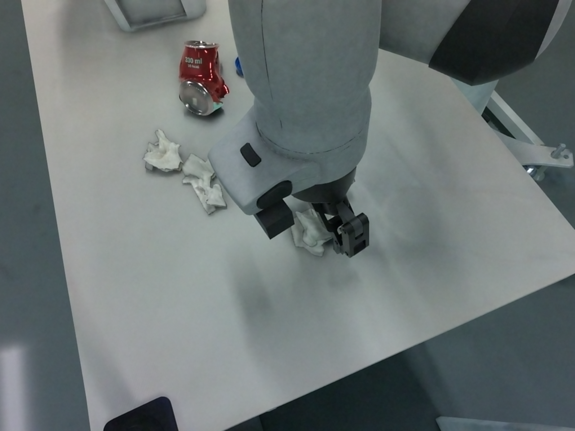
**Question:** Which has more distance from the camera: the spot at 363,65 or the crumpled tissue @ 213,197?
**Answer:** The crumpled tissue @ 213,197.

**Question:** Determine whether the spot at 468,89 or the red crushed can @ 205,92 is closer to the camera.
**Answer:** The red crushed can @ 205,92.

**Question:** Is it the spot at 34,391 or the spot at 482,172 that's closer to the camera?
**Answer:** The spot at 482,172.

